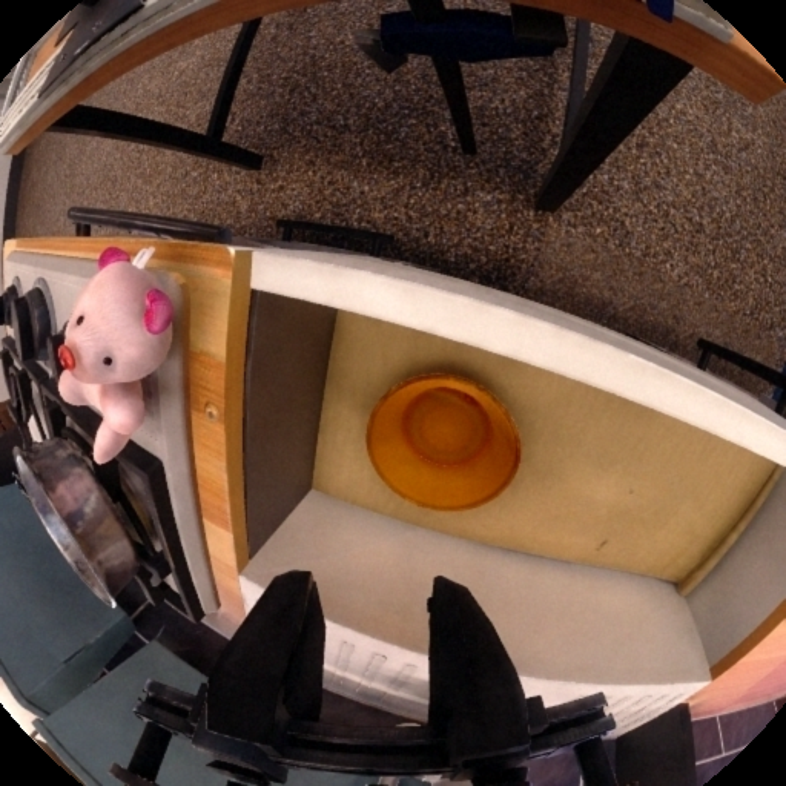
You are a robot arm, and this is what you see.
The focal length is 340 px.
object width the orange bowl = 8.0 centimetres
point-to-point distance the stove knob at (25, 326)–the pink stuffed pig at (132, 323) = 15.2 centimetres
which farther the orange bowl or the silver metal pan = The orange bowl
